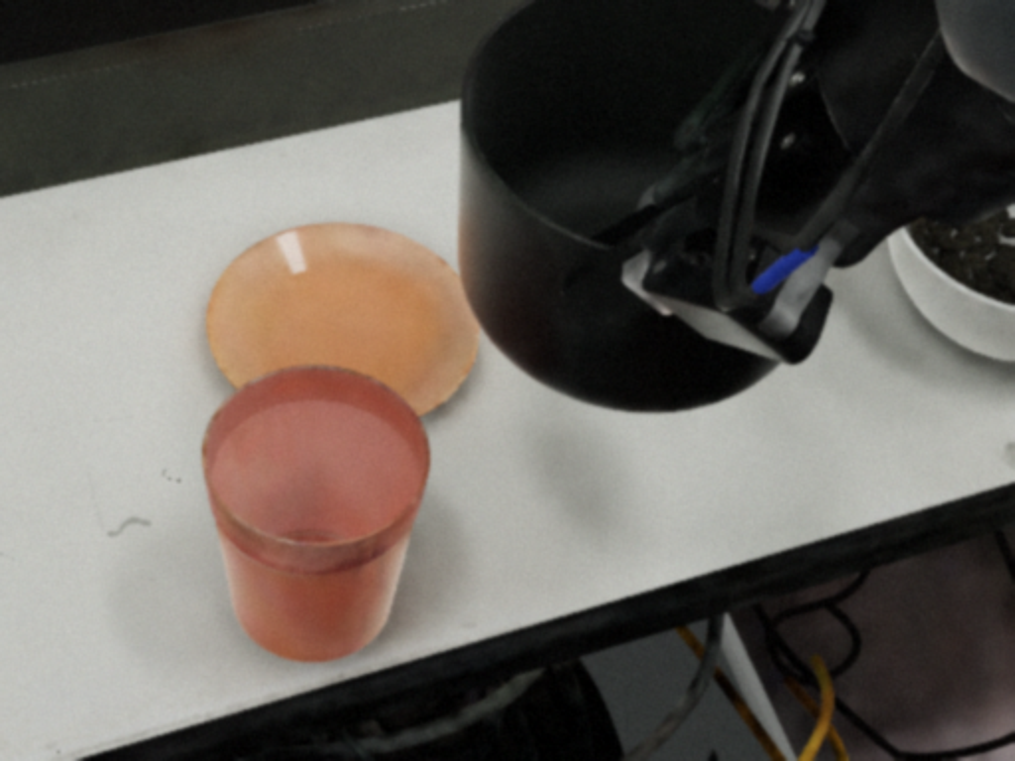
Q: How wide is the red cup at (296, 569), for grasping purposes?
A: Approximately 67 mm
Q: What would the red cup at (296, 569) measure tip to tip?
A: Approximately 103 mm
